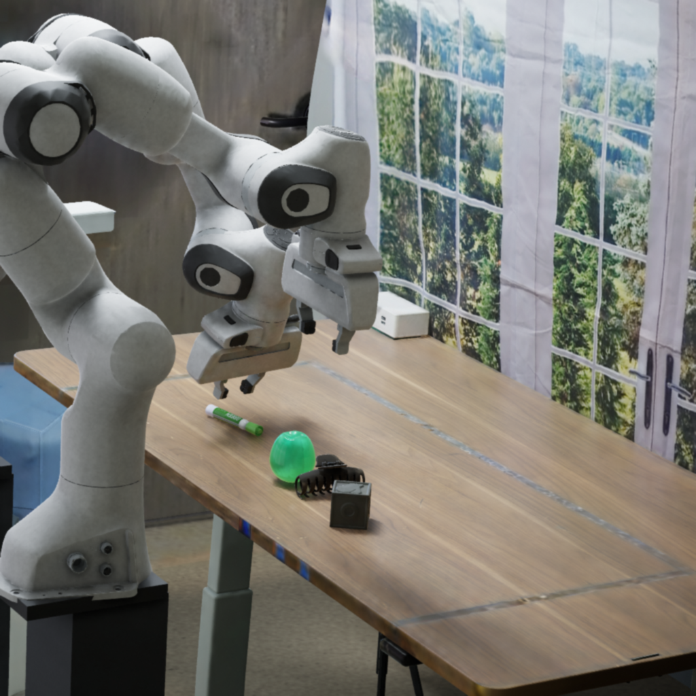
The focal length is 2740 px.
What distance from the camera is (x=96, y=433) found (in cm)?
353.5

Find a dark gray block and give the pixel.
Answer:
(349, 493)

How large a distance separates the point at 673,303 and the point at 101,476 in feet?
3.548

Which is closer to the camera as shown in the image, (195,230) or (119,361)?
(119,361)

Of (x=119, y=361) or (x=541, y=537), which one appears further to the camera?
(x=541, y=537)

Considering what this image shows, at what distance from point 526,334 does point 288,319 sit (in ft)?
1.628

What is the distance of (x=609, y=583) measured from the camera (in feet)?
12.318

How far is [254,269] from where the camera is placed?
13.570ft

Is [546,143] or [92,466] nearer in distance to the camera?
[92,466]

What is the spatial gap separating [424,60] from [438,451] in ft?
2.657

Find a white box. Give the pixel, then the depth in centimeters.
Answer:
(402, 312), 480.5 centimeters

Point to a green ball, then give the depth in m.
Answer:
(287, 457), 4.030 m

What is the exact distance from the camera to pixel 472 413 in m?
4.435

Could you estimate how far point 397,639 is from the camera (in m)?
3.568

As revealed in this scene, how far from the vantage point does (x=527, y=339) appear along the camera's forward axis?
457.0 centimetres

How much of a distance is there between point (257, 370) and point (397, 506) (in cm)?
39.6

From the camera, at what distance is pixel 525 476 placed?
4.156m

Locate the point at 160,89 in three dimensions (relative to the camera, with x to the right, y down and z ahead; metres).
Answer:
(-0.235, -0.325, 3.439)

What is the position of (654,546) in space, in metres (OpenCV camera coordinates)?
(0.436, 0.282, 3.903)

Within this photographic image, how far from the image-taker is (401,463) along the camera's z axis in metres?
4.179
